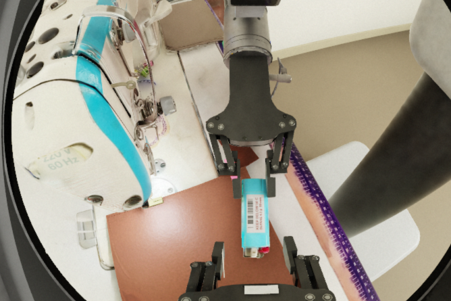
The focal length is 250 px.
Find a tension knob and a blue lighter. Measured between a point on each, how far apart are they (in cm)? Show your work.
Tension knob: pixel (165, 105), depth ≈ 20.5 cm
Blue lighter: pixel (256, 226), depth ≈ 21.6 cm
Gap across the image ≈ 13.6 cm
Depth gap = 21.6 - 20.5 = 1.1 cm
Straight-line distance = √(gap across the image² + depth gap²) = √(13.6² + 1.1²) = 13.6 cm
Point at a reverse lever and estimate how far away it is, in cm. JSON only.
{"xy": [165, 7], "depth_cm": 37.5}
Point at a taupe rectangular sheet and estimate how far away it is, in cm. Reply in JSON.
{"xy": [188, 15], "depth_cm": 51.6}
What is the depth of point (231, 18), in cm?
28.1
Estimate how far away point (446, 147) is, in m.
0.207
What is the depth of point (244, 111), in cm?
24.8
